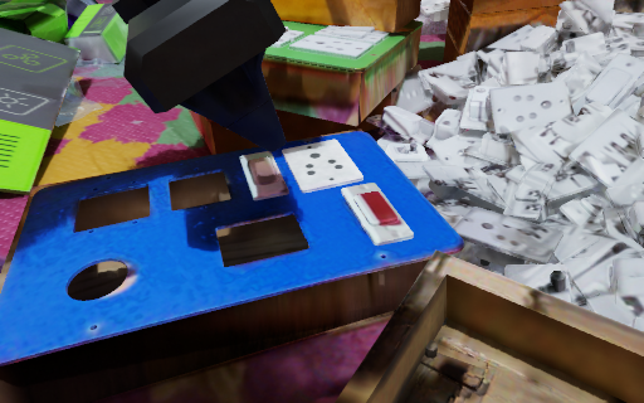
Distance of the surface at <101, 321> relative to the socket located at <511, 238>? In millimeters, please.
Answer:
About 226 millimetres.
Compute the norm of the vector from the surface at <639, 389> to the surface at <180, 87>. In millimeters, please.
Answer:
About 207 millimetres.
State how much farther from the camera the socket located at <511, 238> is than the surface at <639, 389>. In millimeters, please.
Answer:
About 105 millimetres.
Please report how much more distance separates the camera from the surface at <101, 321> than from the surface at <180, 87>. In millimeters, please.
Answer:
About 40 millimetres.
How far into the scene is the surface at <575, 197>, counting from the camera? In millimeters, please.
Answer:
About 326 millimetres.
